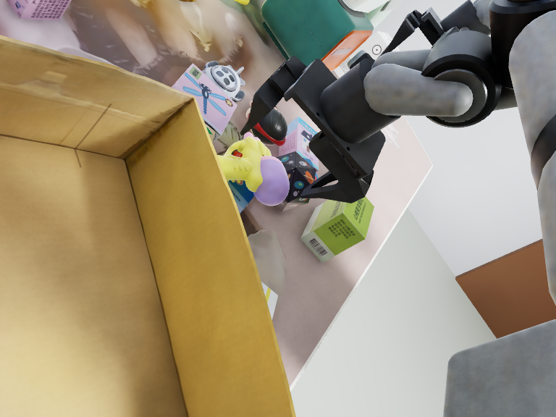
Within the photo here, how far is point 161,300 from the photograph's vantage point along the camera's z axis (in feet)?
1.190

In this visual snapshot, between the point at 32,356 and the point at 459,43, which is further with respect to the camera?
the point at 459,43

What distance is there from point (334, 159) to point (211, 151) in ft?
0.374

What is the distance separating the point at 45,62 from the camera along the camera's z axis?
0.283 meters

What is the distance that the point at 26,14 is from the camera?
1.340 ft

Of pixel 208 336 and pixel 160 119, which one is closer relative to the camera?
pixel 208 336

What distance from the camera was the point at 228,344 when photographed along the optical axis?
0.312m

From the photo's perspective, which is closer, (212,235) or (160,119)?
(212,235)

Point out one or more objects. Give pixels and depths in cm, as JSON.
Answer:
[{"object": "lime green medicine box", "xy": [345, 218], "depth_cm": 52.3}, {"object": "yellow purple water pistol", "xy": [261, 174], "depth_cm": 46.6}]

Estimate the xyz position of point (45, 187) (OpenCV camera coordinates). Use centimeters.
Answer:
(-17.8, -1.6, 34.2)

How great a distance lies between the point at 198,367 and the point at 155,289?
0.077 meters

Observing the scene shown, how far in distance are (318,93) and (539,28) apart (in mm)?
179

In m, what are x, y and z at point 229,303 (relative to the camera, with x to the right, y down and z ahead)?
(-0.035, 0.067, 0.316)

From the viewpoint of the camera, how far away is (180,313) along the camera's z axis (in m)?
0.347

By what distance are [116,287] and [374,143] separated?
257mm

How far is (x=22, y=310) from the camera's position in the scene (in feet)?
0.941

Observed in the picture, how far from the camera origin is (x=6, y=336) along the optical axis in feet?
0.896

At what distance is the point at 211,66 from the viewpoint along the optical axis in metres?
0.542
